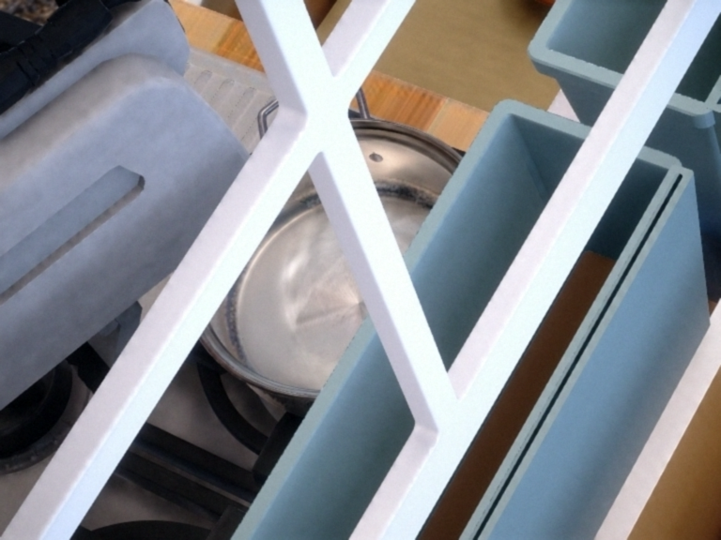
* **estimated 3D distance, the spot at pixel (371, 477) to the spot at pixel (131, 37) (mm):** 125
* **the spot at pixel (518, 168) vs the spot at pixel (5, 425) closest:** spot at pixel (518, 168)
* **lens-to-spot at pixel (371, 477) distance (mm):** 563
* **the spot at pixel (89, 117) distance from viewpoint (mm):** 555
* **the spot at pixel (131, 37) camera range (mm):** 564
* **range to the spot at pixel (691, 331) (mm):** 595
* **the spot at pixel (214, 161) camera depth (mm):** 593
